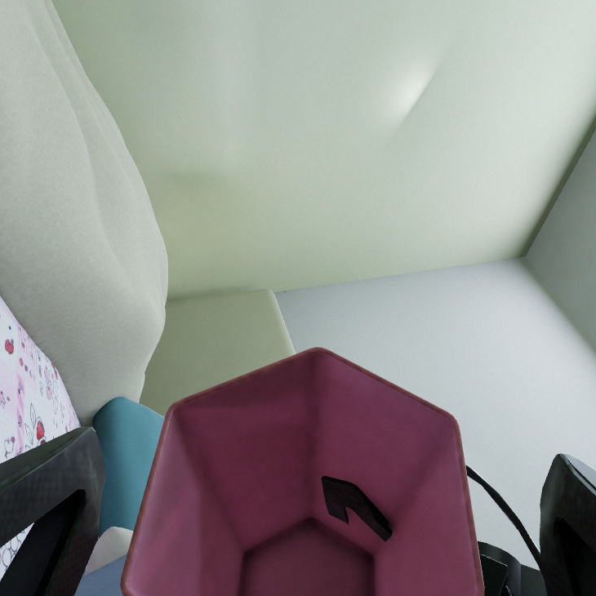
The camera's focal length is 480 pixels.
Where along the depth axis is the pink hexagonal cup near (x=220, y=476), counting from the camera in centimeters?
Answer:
13 cm
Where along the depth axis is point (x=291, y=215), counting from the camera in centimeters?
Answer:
202 cm
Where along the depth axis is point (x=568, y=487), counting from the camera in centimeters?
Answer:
8 cm
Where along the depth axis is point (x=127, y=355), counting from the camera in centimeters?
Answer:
120 cm
